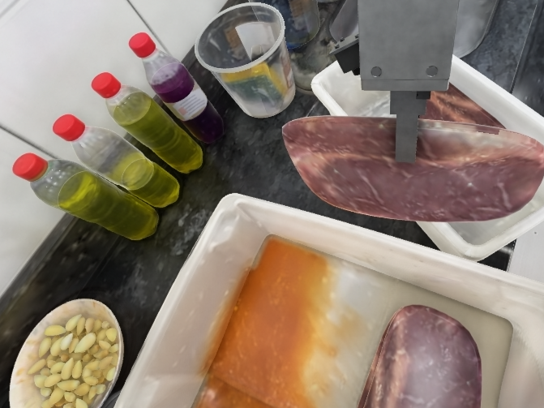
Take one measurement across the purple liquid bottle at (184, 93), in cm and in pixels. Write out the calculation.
Actual size ≈ 5.9 cm
Edge pixels: (168, 108), (197, 83)
Size in pixels = √((197 − 168)² + (108 − 83)²) = 38 px
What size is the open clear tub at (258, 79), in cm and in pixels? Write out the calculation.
Actual size ≈ 18.7 cm
Edge pixels: (218, 13), (293, 96)
Size in pixels = √((293 − 218)² + (96 − 13)²) = 112 px
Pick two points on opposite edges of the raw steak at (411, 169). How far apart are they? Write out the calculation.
Actual size ≈ 20.0 cm
Edge pixels: (292, 161), (543, 178)
Size in pixels = √((543 − 292)² + (178 − 161)²) = 252 px
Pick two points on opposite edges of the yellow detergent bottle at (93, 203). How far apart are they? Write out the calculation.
Actual size ≈ 6.2 cm
Edge pixels: (86, 220), (104, 178)
Size in pixels = √((104 − 86)² + (220 − 178)²) = 46 px
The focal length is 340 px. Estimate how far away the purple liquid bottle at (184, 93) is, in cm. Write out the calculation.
Depth = focal length × actual size / size in pixels = 340 × 5.9 / 38 = 52.8 cm
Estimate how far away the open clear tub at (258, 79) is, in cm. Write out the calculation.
Depth = focal length × actual size / size in pixels = 340 × 18.7 / 112 = 56.8 cm
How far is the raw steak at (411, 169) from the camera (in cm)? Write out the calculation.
Depth = focal length × actual size / size in pixels = 340 × 20.0 / 252 = 27.0 cm
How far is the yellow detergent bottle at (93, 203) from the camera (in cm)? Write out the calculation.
Depth = focal length × actual size / size in pixels = 340 × 6.2 / 46 = 45.8 cm
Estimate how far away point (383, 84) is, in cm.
17.7
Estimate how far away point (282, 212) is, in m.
0.411
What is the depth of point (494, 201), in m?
0.276
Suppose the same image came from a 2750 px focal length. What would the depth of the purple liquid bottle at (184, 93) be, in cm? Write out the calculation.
Depth = focal length × actual size / size in pixels = 2750 × 5.9 / 38 = 427.0 cm
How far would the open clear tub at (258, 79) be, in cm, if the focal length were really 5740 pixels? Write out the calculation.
Depth = focal length × actual size / size in pixels = 5740 × 18.7 / 112 = 958.4 cm
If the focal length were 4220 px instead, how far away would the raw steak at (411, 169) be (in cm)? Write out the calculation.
Depth = focal length × actual size / size in pixels = 4220 × 20.0 / 252 = 334.9 cm
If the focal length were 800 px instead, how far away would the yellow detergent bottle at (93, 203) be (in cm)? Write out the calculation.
Depth = focal length × actual size / size in pixels = 800 × 6.2 / 46 = 107.8 cm
